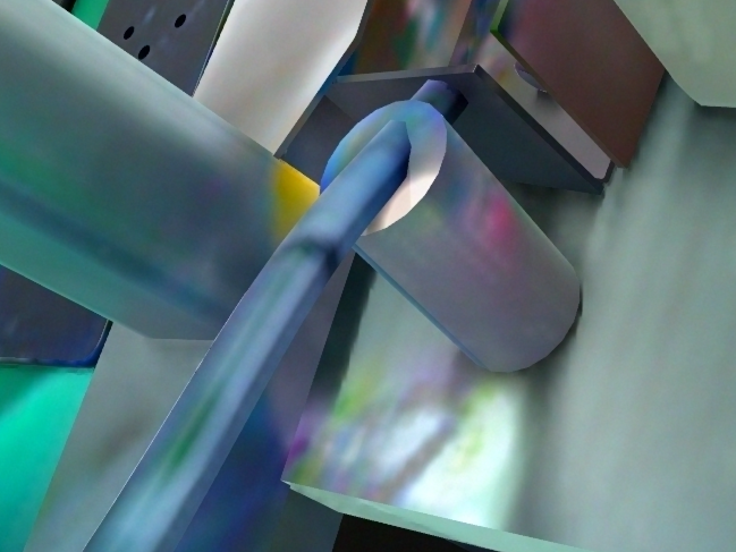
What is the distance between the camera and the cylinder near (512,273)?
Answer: 26.6 centimeters
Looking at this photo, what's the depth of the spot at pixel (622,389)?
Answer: 26.9 centimeters
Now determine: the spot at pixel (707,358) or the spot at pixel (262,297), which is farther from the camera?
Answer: the spot at pixel (707,358)
